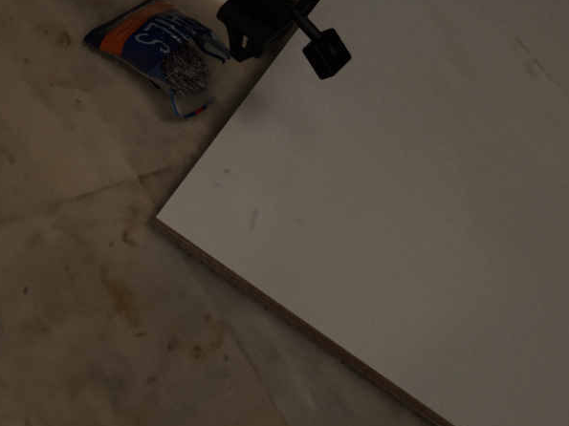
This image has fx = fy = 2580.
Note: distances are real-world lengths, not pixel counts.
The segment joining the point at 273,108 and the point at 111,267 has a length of 1 foot.
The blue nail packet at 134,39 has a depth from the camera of 10 feet.
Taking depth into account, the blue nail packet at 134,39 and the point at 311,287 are 1 foot apart.
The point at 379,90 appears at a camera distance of 10 feet.
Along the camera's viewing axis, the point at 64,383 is 9 feet out.
